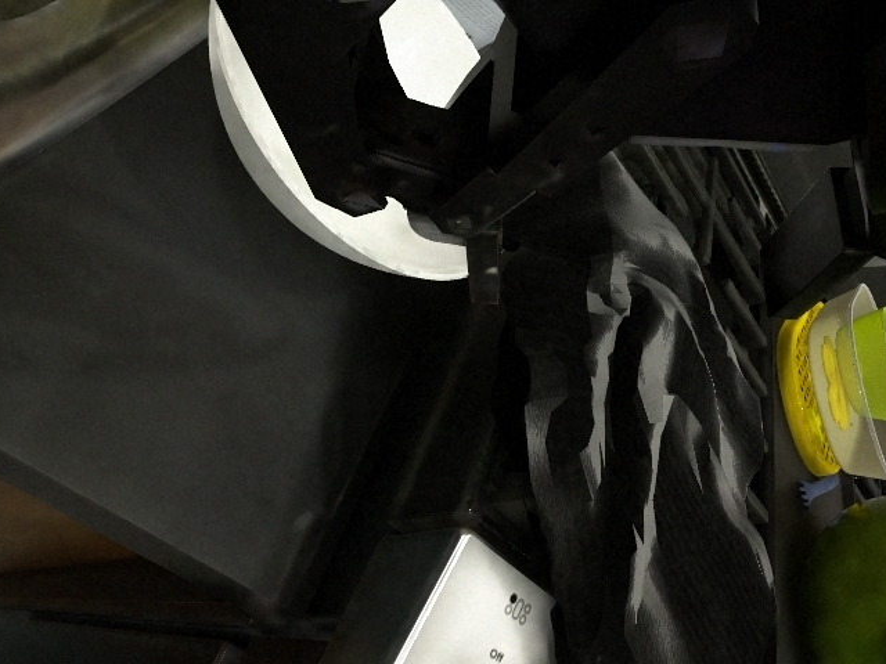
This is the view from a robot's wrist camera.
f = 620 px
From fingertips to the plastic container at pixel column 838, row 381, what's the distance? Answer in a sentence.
The plastic container at pixel column 838, row 381 is 43.0cm away.
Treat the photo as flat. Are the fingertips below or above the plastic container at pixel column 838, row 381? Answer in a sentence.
The fingertips appear above the plastic container at pixel column 838, row 381 in the photo.
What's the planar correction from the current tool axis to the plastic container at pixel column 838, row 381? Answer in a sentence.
Move the gripper 25.5cm right and 8.1cm up.
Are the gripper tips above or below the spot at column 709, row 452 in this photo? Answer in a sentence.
The gripper tips appear above the spot at column 709, row 452 in the photo.
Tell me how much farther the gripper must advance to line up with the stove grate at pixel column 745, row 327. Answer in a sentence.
That'd be 33.9cm.
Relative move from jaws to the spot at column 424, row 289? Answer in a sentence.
Move 7.8cm left, 8.9cm up and 18.5cm forward.
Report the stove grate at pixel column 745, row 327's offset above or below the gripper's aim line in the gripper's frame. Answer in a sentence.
Shift 13.0cm up.
